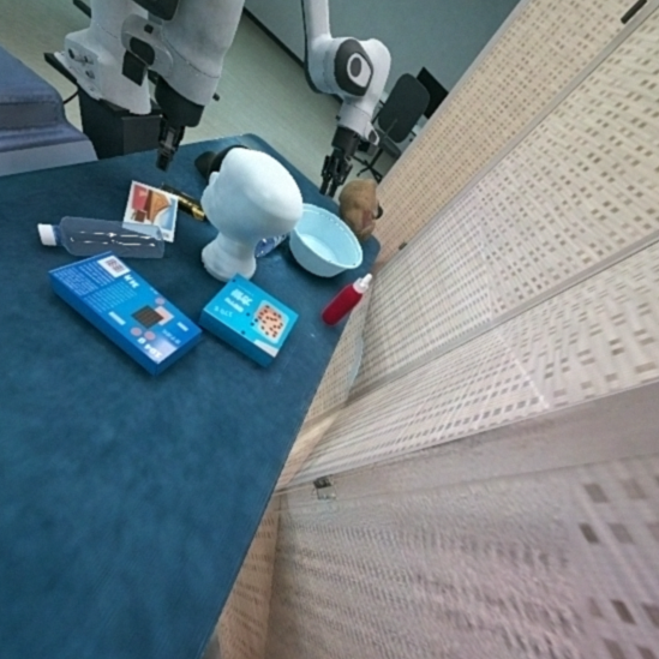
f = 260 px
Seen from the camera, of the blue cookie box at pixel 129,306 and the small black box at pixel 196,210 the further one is the small black box.
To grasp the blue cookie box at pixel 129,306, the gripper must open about 11.0 cm.
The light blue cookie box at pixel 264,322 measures 16.3 cm across.
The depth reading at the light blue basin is 91.2 cm.
